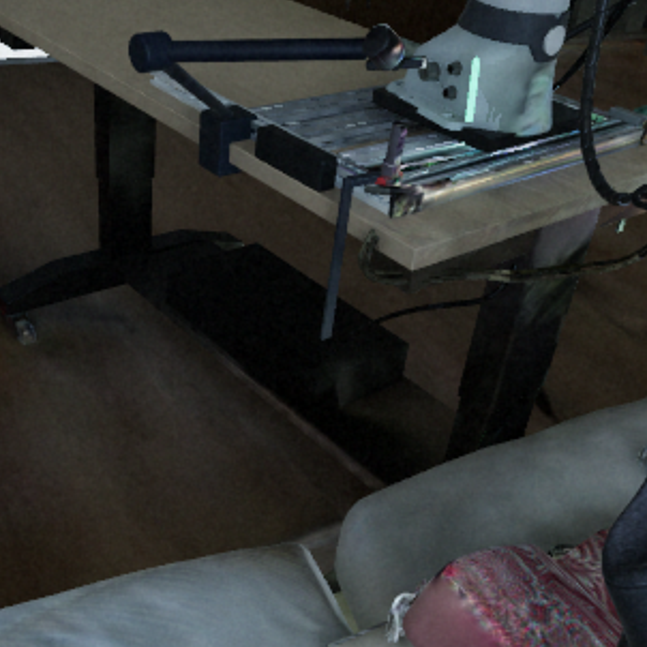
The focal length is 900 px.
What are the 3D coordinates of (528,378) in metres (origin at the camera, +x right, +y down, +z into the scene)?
(0.285, 0.077, 1.289)

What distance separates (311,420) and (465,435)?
37.8 centimetres

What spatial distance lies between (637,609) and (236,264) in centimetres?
144.9

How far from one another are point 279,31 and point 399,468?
80.5 centimetres

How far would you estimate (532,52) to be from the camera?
1.09 meters

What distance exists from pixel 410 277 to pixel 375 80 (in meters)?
0.54

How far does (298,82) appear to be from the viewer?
1387 millimetres

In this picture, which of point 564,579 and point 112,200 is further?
point 112,200

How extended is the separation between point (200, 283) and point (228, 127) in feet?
2.37

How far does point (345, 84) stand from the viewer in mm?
1402

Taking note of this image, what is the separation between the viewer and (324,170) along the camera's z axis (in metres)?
1.03

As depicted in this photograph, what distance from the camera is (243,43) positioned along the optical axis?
2.460ft

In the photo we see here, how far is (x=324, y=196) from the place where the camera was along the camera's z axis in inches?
40.71

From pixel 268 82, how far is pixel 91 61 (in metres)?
0.28

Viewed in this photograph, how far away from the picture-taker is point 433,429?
1652mm

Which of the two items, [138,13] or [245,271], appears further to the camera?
[245,271]

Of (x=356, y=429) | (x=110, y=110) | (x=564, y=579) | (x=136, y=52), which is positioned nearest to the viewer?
(x=136, y=52)

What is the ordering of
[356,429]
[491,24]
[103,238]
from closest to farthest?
[491,24], [356,429], [103,238]

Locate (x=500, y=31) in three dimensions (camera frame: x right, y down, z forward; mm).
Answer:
(205, -341, 1084)

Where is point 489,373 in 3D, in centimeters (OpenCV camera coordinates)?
(22.5, 6.9, 125.3)

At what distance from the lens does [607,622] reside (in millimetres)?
779

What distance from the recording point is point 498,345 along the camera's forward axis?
4.032 ft

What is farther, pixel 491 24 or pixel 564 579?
pixel 491 24
